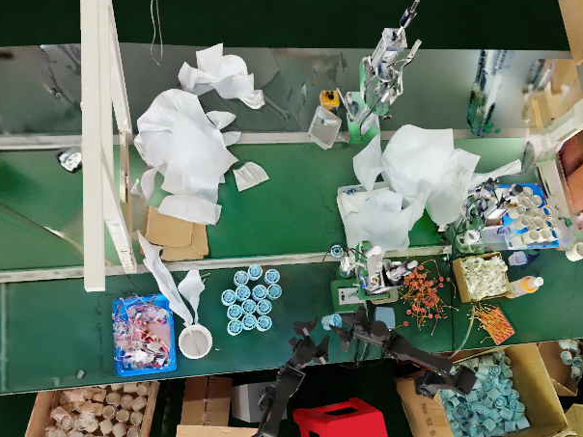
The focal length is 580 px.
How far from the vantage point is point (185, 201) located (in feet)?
7.458

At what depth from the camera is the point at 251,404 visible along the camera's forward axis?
2.149 m

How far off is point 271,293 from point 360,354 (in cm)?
42.8

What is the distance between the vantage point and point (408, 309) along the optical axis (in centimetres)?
237.5

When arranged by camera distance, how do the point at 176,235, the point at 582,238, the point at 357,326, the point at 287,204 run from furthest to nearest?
the point at 582,238 > the point at 287,204 > the point at 176,235 > the point at 357,326

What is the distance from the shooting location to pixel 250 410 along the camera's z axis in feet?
7.027

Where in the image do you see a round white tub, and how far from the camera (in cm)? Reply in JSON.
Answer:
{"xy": [188, 341], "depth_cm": 216.8}

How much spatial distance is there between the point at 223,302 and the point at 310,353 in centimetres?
46.2

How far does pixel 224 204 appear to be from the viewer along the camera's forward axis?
235.6 centimetres

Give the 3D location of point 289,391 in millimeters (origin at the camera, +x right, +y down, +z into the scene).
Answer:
(-8, 569, 1897)

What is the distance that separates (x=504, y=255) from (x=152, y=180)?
59.89 inches

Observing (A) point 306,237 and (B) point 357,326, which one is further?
(A) point 306,237

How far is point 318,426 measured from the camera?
2.534 meters

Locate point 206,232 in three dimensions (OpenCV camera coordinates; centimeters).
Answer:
(-33.9, 5.8, 230.0)

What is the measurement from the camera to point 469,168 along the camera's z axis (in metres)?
2.403

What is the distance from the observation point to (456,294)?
2.433 metres

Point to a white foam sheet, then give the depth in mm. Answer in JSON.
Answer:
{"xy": [386, 207], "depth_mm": 2372}

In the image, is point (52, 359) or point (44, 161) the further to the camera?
point (44, 161)

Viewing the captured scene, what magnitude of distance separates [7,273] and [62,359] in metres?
0.378
